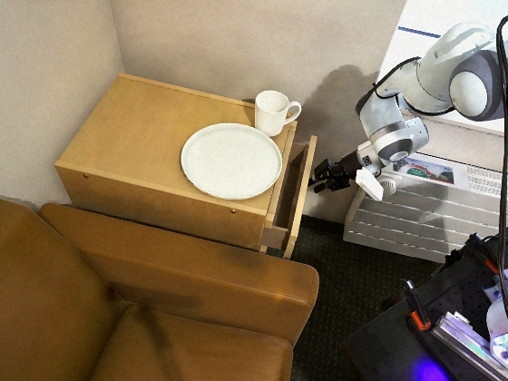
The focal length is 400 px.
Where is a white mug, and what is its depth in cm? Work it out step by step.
Pixel: (274, 101)
Endpoints: (262, 132), (283, 94)
Span in pixels = sqrt((283 - 262)^2 + (132 - 94)^2) = 43 px
True span ≈ 11.7 cm
Depth = focal length * true span / span in pixels = 400 * 11.7 / 43 = 108.8 cm
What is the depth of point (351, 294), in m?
1.677
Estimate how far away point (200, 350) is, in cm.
104.0
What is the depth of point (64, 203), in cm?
116.1
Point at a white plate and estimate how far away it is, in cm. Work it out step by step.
Pixel: (205, 153)
Endpoints: (181, 161), (281, 161)
Span in pixels = 281 - 181 = 100 px
True span ≈ 26.4 cm
Depth = focal length * true span / span in pixels = 400 * 26.4 / 100 = 105.6 cm
